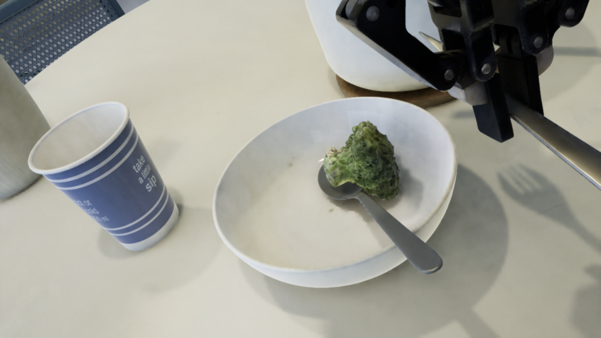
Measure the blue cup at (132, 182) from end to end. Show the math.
Actual span ≈ 13.1 cm
Edges: (59, 122), (177, 219)
Apparent span = √((177 - 59)² + (219 - 122)²) = 153 px
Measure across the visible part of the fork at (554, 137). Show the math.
Actual span ≈ 1.2 cm
Edges: (547, 147), (562, 128)
Apparent span = √((562 - 547)² + (147 - 128)²) = 24 px
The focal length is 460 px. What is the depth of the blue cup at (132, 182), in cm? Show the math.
Depth = focal length · actual span / apparent span = 460 · 13.1 / 153 = 39.4 cm
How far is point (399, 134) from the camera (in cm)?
37.7
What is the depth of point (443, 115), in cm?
42.4
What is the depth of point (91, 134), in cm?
41.0
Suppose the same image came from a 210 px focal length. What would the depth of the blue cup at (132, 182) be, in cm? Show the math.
Depth = focal length · actual span / apparent span = 210 · 13.1 / 153 = 18.0 cm
